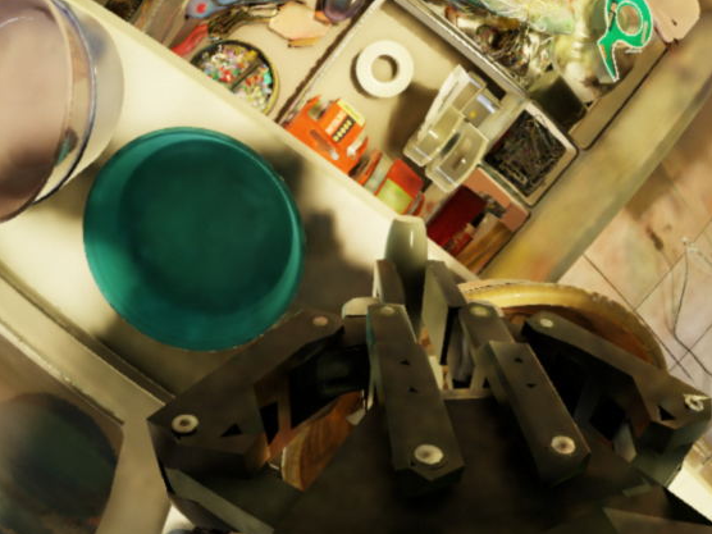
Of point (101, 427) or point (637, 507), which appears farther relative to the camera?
point (101, 427)

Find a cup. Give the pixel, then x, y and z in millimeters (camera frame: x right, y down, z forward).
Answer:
(104, 95), at (-116, -81, 188)

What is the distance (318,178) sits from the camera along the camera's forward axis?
0.806 ft

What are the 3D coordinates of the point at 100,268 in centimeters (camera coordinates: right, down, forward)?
(-13.4, 0.0, 22.3)

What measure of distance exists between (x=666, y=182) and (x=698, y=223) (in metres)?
0.207

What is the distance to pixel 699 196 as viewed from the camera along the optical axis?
1.201 m

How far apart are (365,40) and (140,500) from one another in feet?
1.310

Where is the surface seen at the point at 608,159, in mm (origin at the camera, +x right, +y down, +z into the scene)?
(216, -93, 358)

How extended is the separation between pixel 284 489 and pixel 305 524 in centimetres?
1.3

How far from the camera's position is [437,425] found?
8.0 cm

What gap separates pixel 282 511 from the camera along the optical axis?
74 millimetres

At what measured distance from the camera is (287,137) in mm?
256

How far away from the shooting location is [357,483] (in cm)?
7.6

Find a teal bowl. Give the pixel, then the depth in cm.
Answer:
[177, 238], 25.1 cm

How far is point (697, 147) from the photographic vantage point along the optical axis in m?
1.144

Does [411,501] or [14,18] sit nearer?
[411,501]

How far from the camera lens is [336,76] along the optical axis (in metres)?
0.412

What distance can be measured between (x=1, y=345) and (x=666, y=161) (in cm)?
150.6

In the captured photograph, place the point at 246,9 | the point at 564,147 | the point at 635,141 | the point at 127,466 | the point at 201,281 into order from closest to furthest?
the point at 127,466
the point at 201,281
the point at 635,141
the point at 246,9
the point at 564,147
